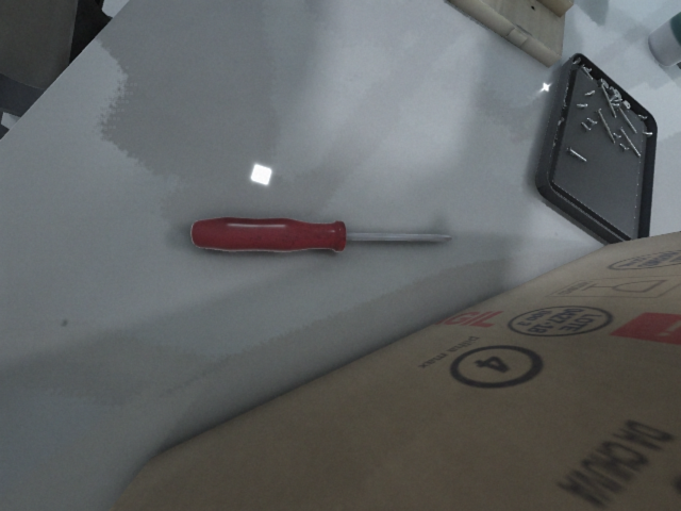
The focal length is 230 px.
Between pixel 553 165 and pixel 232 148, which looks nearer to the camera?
pixel 232 148

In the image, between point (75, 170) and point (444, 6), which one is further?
point (444, 6)

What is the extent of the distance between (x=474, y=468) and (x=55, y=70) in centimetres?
72.2

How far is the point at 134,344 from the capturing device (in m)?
0.14

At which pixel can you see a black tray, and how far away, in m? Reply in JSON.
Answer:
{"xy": [614, 193], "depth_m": 0.275}

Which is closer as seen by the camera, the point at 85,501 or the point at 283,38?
the point at 85,501

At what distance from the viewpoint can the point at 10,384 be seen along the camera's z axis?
12.1 centimetres

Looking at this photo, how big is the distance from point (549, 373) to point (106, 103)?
285 mm

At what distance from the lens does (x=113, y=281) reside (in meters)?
0.14

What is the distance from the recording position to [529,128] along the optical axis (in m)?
0.27

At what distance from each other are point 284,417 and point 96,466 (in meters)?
0.11

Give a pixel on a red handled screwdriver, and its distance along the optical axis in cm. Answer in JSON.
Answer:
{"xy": [332, 233], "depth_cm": 16.0}

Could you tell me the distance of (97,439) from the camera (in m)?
0.13

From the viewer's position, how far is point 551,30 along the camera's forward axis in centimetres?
28.2

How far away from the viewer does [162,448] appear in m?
0.13

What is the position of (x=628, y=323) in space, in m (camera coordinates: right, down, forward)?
(0.125, 0.029, 0.099)

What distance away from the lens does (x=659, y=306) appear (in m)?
0.10

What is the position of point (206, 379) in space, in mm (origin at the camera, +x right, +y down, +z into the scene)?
(-84, 78, 144)

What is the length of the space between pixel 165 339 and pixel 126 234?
7.1 cm
